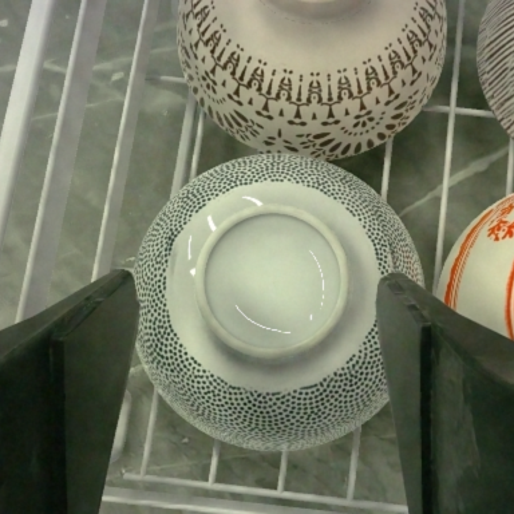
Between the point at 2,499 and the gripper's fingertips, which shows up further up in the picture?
the gripper's fingertips

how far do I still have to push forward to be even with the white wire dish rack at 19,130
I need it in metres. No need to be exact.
0.03

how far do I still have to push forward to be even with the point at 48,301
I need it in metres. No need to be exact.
0.07

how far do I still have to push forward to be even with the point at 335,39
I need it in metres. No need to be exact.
0.10

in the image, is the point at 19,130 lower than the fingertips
no

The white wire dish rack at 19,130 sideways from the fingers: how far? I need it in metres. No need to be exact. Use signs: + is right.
-0.06

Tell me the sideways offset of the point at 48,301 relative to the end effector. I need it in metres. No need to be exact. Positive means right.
-0.11

